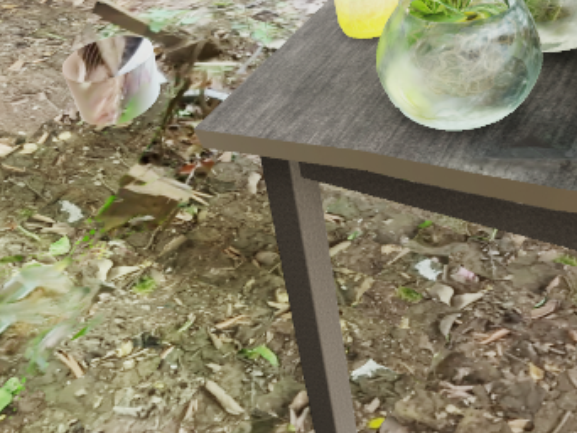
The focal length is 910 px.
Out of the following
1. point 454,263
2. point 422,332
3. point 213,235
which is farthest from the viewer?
point 213,235

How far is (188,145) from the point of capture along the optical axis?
2.26 meters

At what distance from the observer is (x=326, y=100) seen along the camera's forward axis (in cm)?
104.6

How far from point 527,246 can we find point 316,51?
824 mm

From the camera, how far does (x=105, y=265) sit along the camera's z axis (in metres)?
1.96

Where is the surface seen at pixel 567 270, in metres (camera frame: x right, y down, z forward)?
(0.518, 0.101, 1.739)

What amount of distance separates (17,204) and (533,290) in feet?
3.97

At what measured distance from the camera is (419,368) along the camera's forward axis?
1613 mm

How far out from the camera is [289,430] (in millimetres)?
1535

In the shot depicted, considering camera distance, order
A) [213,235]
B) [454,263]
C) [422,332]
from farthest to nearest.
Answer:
[213,235] → [454,263] → [422,332]

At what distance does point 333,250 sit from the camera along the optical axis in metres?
1.89

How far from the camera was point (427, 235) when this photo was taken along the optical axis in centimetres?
188.5

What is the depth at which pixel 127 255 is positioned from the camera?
6.472 feet

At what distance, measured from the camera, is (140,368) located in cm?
169.0

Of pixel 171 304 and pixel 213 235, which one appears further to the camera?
pixel 213 235

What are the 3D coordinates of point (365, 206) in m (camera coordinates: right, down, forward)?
(0.164, -0.021, 1.988)

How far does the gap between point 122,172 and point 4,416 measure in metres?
0.76

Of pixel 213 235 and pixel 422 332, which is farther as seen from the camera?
pixel 213 235

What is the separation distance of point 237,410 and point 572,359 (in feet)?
1.89

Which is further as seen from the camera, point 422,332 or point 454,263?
point 454,263

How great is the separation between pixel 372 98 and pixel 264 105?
0.13m

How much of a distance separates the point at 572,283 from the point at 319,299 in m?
0.64

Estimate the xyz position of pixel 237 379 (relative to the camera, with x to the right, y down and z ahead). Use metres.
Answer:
(-0.093, 0.295, 1.638)
